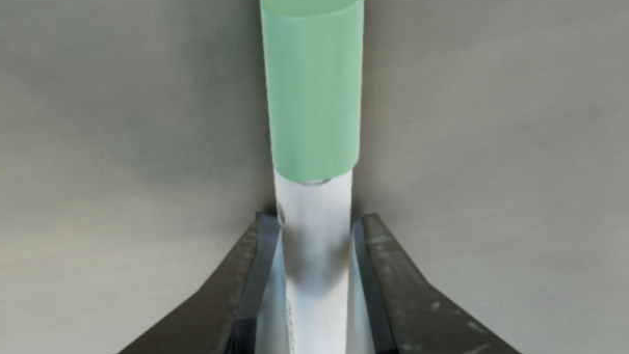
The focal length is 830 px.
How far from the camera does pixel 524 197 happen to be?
14.7 centimetres

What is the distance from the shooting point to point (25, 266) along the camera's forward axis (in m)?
0.166

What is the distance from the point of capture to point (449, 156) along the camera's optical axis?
0.451 ft

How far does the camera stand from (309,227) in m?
0.130

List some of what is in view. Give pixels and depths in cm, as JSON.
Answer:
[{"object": "green cap", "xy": [308, 15], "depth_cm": 9.6}]

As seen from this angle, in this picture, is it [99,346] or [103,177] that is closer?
[103,177]

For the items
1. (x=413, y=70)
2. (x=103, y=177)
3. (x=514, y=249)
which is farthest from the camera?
(x=514, y=249)

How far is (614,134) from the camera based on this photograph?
13.3cm

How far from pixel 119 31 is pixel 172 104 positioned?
0.053 feet

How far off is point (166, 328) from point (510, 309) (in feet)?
0.343

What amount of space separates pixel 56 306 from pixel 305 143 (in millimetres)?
91

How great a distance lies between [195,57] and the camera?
11.8 centimetres

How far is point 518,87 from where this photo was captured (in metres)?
0.124

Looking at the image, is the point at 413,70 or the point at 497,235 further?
the point at 497,235

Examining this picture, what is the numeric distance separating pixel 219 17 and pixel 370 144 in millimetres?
36

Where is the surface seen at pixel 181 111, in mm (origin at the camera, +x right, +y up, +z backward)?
(-21, 10, -128)

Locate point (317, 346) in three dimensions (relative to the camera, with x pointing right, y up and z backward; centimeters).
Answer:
(0.1, -3.4, -16.6)

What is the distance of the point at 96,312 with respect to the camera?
0.597 feet
